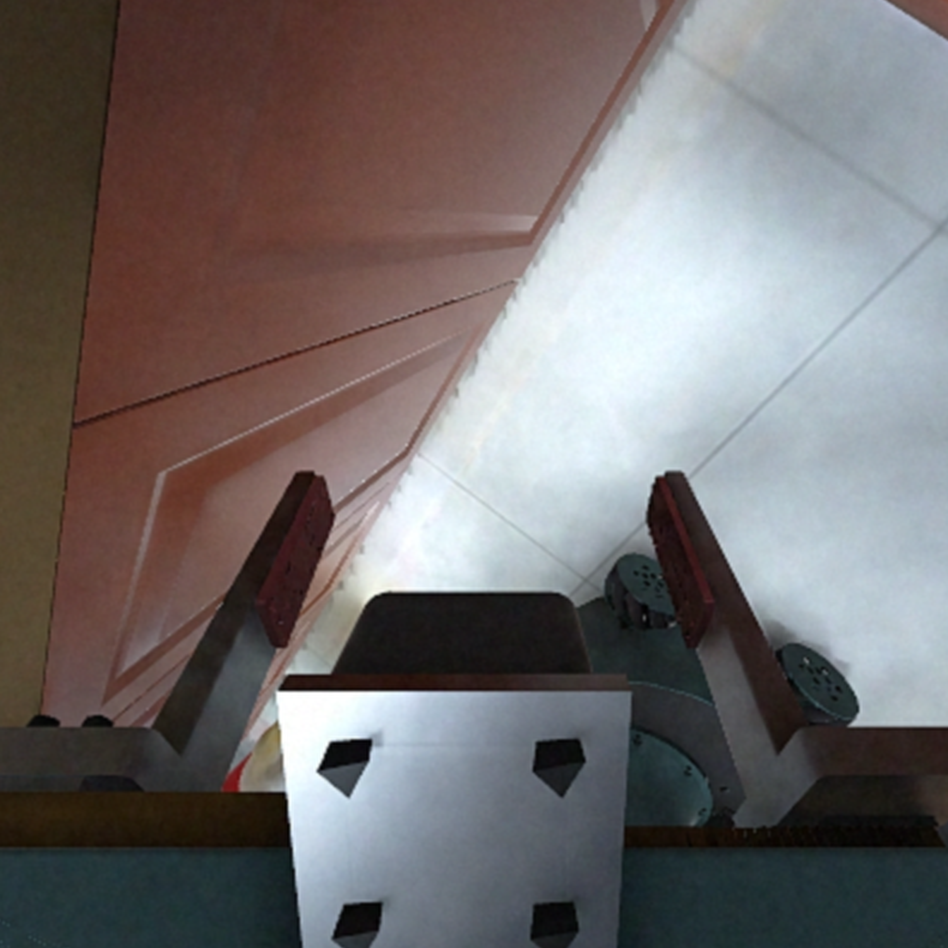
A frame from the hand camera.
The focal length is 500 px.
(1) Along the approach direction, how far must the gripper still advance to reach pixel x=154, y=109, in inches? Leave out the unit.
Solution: 3.2
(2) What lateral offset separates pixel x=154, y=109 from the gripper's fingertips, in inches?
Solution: 4.1 to the left
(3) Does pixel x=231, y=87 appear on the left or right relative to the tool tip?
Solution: left
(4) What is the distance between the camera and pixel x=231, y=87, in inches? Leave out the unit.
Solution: 6.7
